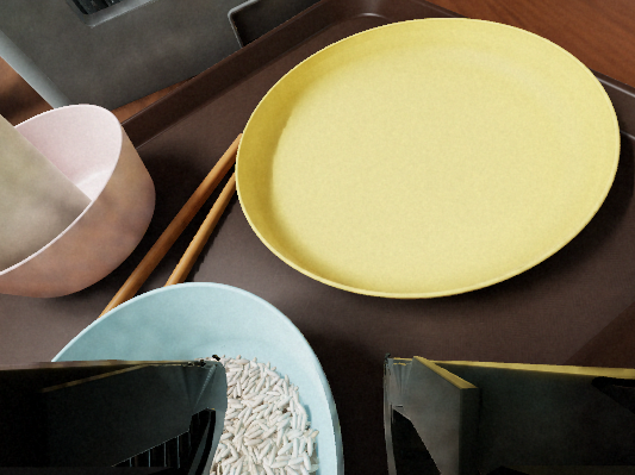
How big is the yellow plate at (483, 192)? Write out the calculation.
Physical size: about 18.6 cm
Edge pixels: (235, 158), (619, 158)
Size in pixels = 619 - 235 = 384 px
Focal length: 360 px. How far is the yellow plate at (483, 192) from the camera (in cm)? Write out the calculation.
Depth = focal length * physical size / size in pixels = 360 * 18.6 / 384 = 17.4 cm
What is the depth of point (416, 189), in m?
0.188
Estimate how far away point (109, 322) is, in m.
0.138
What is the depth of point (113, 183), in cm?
17.9
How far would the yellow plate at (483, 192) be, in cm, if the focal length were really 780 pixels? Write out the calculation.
Depth = focal length * physical size / size in pixels = 780 * 18.6 / 384 = 37.8 cm
